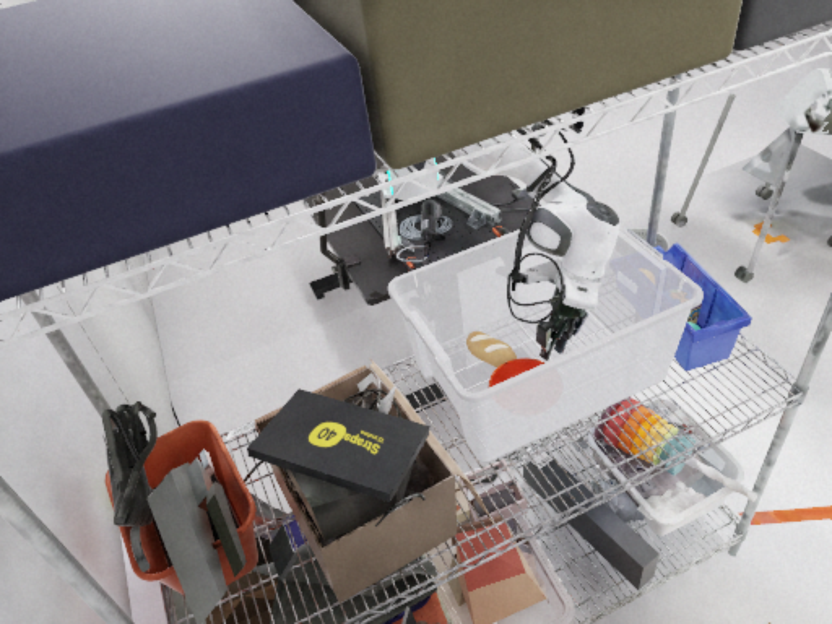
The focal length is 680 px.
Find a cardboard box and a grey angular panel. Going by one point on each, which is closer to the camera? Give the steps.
Cardboard box: at (345, 532), depth ≈ 115.0 cm
Grey angular panel: at (181, 502), depth ≈ 101.9 cm
Compare the depths: 101.9 < 115.0
Closer: grey angular panel
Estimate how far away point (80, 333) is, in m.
1.69
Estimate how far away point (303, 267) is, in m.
3.16
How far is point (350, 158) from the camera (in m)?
0.68
